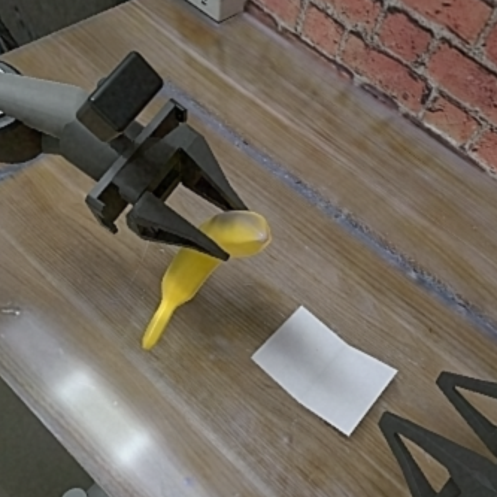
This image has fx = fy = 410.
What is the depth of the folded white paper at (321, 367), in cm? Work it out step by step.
Physical span: about 14.7 cm
Edges: (273, 334), (372, 403)
Apparent span = sqrt((372 - 273)^2 + (403 - 334)^2) = 121 px
Depth = focal length * physical span / apparent span = 410 * 14.7 / 121 = 49.8 cm
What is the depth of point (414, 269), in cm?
60.4
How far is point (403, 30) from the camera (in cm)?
65.3
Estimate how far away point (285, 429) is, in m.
0.480
